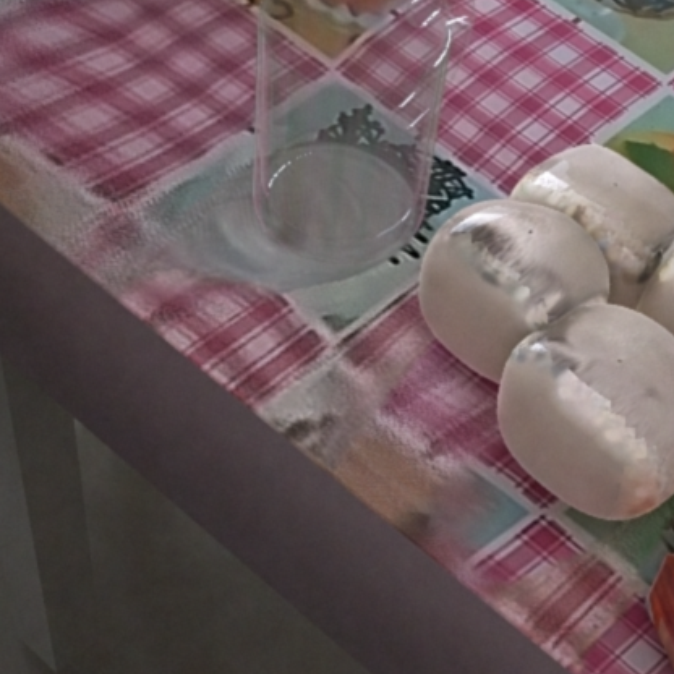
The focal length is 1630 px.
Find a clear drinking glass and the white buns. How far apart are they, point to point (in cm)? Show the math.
Clear drinking glass: at (318, 112), depth: about 68.6 cm
White buns: at (639, 383), depth: about 65.8 cm
Difference across the image: about 17.4 cm
Depth difference = 68.6 - 65.8 = 2.8 cm
Total distance = sqrt(difference across the image^2 + depth difference^2) = sqrt(17.4^2 + 2.8^2) = 17.6 cm
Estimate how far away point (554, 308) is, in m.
0.685
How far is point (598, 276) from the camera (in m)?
0.699
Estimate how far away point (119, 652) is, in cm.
144.3
